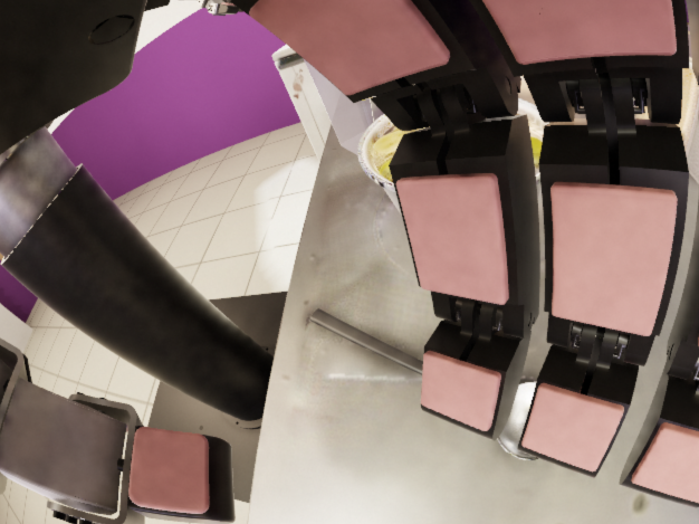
From where the picture was taken, the long steel spoon @ column 390, row 354 is about 16.7 cm away.
The camera is separated from the surface at column 332, row 516 by 12.4 cm.
Of the surface at column 35, row 148 and the surface at column 596, row 514, the one farther from the camera is the surface at column 35, row 148.
The picture puts the surface at column 369, row 464 at a depth of 13.9 cm.
The camera is separated from the surface at column 232, row 344 by 50.1 cm.
